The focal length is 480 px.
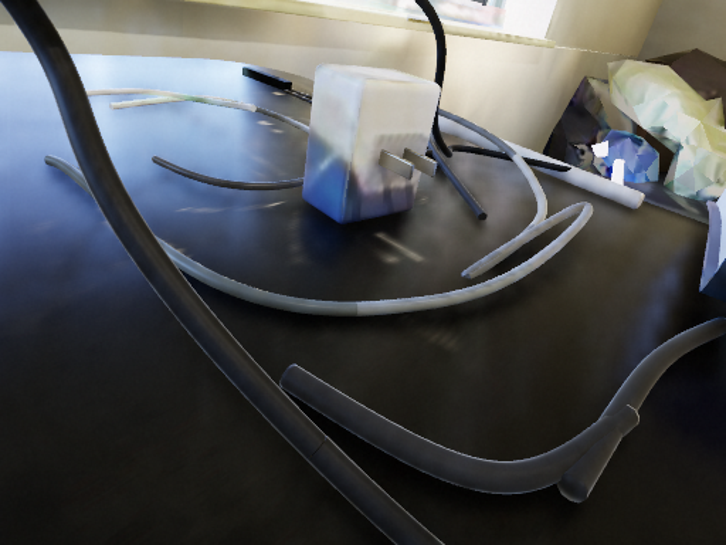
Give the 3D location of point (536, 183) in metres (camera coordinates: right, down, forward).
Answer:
(0.086, -0.044, 0.235)

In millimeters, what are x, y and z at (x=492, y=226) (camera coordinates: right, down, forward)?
(59, -21, 216)

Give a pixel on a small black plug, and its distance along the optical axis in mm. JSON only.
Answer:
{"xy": [248, 70], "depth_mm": 392}

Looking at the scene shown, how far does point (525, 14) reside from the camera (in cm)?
117.9

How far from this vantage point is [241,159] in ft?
0.753

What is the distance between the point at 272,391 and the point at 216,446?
30mm

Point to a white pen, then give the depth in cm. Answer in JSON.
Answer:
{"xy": [592, 182], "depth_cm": 28.5}

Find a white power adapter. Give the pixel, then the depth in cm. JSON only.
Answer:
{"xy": [362, 148], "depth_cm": 17.1}

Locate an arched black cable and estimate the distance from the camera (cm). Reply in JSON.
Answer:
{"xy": [436, 24], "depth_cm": 19.4}

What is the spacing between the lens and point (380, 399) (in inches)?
4.38

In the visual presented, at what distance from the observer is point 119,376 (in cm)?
10.3

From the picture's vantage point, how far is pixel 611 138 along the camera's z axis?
4.617ft

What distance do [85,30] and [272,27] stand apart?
8.82 inches

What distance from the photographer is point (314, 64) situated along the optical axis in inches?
26.53

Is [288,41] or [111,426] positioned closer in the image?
[111,426]

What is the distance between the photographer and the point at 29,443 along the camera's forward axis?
8.6 centimetres

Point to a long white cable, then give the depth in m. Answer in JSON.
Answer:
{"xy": [210, 276], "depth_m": 0.134}

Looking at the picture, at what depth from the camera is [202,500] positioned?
0.083 metres

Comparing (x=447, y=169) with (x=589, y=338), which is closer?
(x=589, y=338)

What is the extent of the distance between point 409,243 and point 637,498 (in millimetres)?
111

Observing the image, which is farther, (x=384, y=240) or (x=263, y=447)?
(x=384, y=240)

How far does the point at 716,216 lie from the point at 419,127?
0.170m
